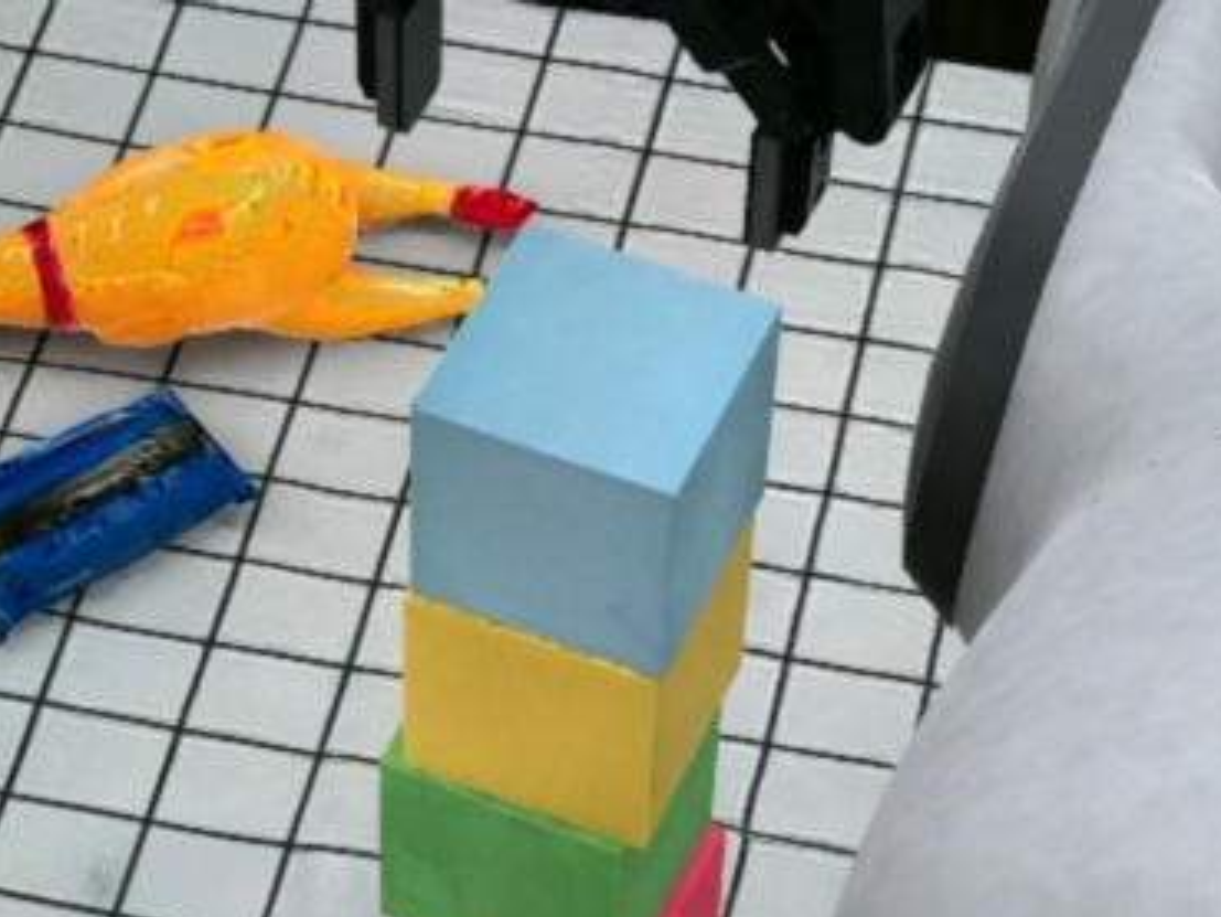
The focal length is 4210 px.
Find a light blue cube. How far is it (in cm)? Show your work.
Location: (610, 385)
Edges: (523, 632), (653, 262)
Size in pixels = √((653 − 523)² + (632 − 262)²) = 392 px
Actual size ≈ 9.9 cm
Distance = focal length × actual size / size in pixels = 4210 × 9.9 / 392 = 106.3 cm
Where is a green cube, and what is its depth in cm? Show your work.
Location: (481, 885)
Edges: (380, 854), (690, 854)
Size in pixels = 690 − 380 = 310 px
Actual size ≈ 8.9 cm
Distance = focal length × actual size / size in pixels = 4210 × 8.9 / 310 = 120.9 cm
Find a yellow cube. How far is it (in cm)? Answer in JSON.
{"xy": [474, 736], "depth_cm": 110.4}
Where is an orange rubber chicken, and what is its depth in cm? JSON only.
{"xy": [236, 246], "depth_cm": 146.5}
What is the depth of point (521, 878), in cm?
113.6
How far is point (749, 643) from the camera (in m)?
1.42
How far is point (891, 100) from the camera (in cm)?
90.7
